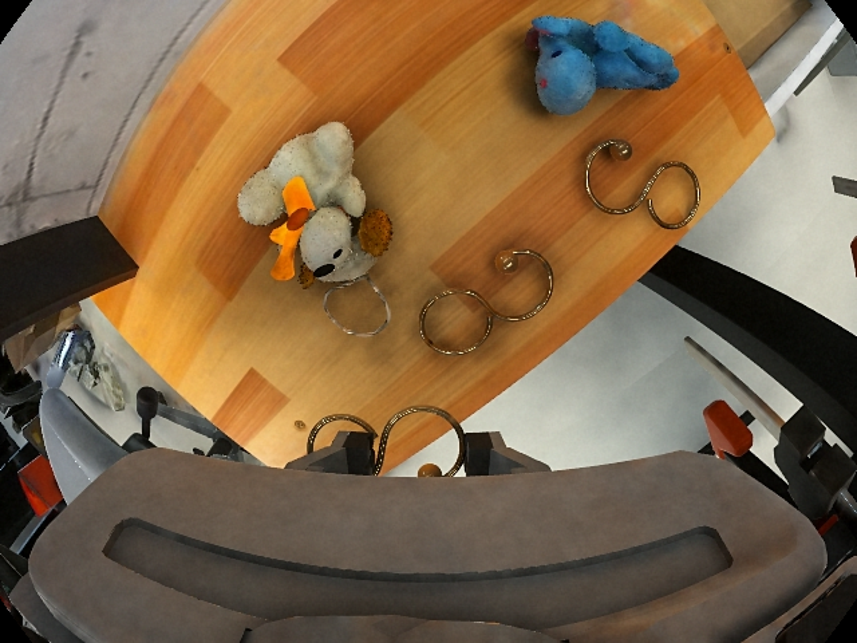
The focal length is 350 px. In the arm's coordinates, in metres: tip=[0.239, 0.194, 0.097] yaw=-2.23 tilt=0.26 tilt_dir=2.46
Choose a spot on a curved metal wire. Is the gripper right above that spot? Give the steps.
Curved metal wire: pixel (510, 259)
Where the gripper would land: (421, 390)
Gap right in the image ≈ 0.038 m
Gap up in the image ≈ 0.073 m
Image right, in the arm's axes = (cos(yaw), sin(yaw)) = (cos(-2.23), sin(-2.23)) = (-0.612, -0.790)
Image up, in the arm's axes = (-sin(yaw), cos(yaw)) = (0.790, -0.612)
Move = gap right * image right + gap up * image up = 0.038 * (-0.612, -0.790) + 0.073 * (0.790, -0.612) = (0.034, -0.075) m
New position = tip + move = (0.239, 0.194) + (0.034, -0.075) = (0.273, 0.119) m
Length of the move = sqrt(0.034^2 + (-0.075)^2) = 0.082 m
Lined up (within 0.02 m)? 0.082 >= 0.02, so no
